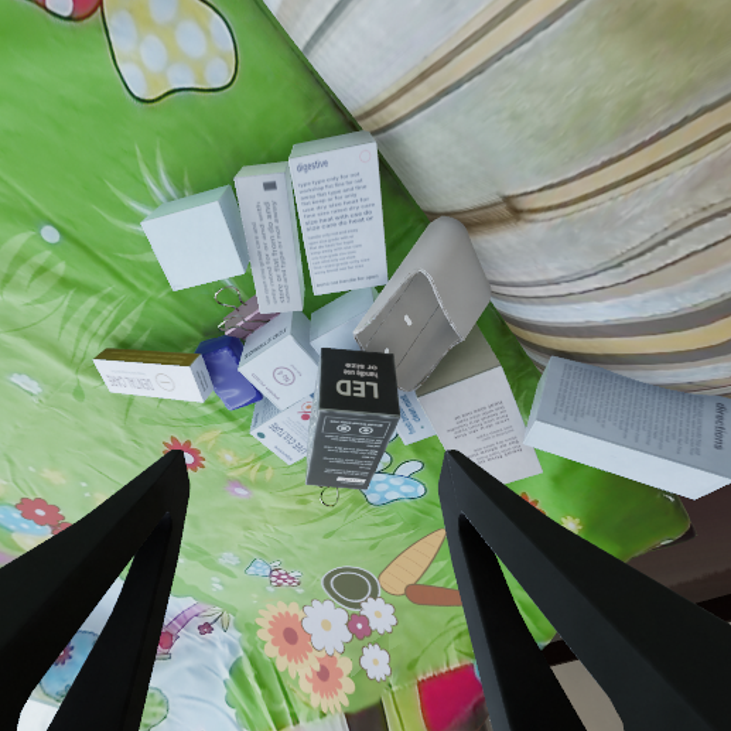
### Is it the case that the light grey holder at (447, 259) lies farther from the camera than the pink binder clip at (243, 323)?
No

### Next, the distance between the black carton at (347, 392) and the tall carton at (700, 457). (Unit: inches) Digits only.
6.5

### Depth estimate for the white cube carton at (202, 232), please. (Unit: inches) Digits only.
7.8

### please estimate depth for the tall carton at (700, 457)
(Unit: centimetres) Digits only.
22.2

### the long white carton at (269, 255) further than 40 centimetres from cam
No

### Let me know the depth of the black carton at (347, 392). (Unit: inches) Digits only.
7.8

